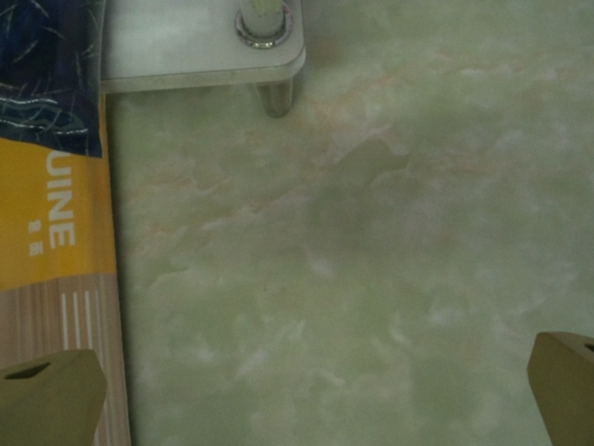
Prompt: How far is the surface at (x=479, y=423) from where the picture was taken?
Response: 247 millimetres.

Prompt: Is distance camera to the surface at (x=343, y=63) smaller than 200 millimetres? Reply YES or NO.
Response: NO.

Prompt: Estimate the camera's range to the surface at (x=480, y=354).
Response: 257 millimetres.

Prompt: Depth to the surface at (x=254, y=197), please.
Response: 288 millimetres.

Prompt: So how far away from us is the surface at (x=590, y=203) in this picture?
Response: 277 millimetres.

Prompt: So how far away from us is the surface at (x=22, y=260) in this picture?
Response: 257 millimetres.

